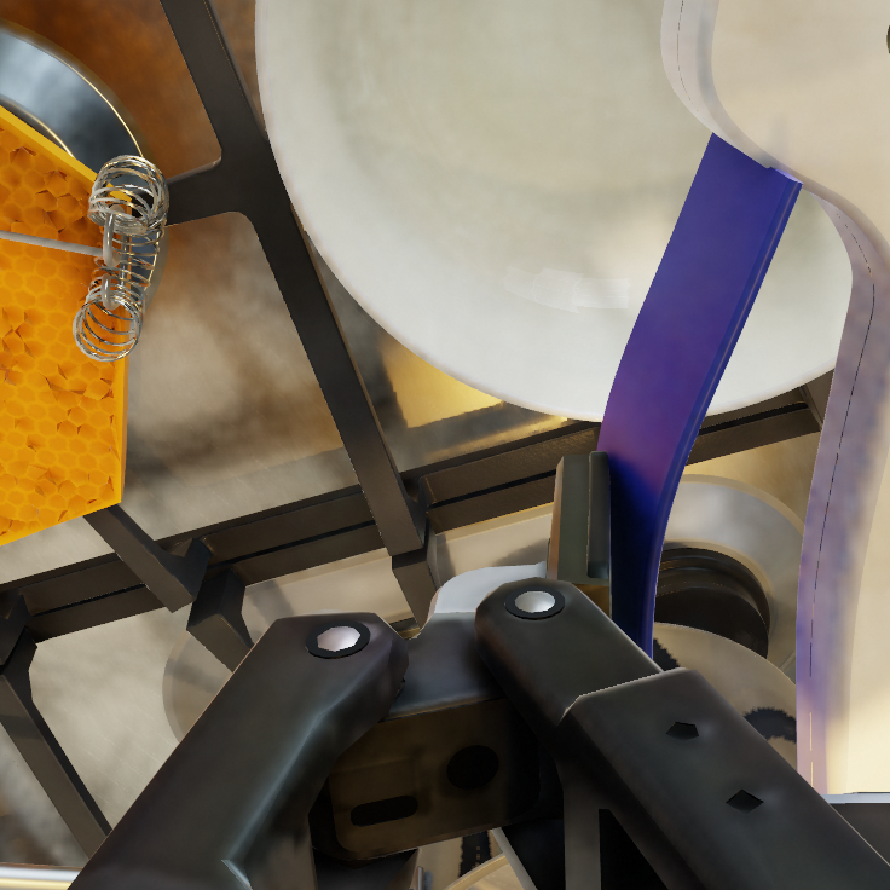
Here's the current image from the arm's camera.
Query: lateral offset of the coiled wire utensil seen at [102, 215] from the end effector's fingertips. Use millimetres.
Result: 153 mm left or so.
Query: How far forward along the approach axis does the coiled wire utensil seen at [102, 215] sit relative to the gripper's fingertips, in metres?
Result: Roughly 0.152 m.
